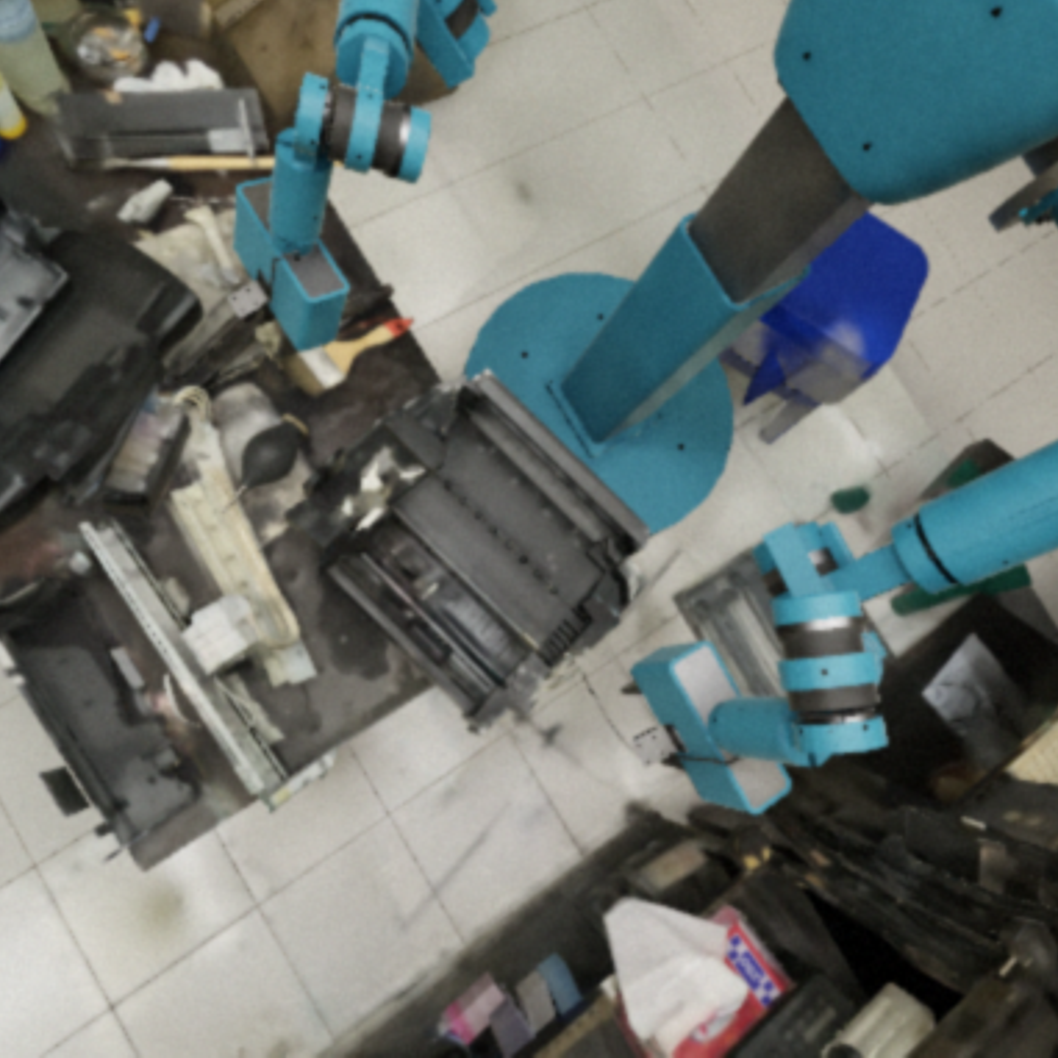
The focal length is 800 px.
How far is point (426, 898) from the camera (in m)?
1.58
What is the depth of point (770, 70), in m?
2.21
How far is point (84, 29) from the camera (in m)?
1.02
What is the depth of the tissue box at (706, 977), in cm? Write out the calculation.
True size ≈ 22.0 cm
Endpoints: (617, 977), (788, 977)
Apparent size = 788 - 617 = 171 px
Distance from the camera = focal length × true size / apparent size = 800 × 22.0 / 171 = 102.9 cm
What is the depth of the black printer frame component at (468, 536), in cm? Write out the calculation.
True size ≈ 37.4 cm
Endpoints: (367, 430), (583, 655)
Apparent size = √((583 - 367)² + (655 - 430)²) = 312 px
Distance from the camera = focal length × true size / apparent size = 800 × 37.4 / 312 = 95.9 cm
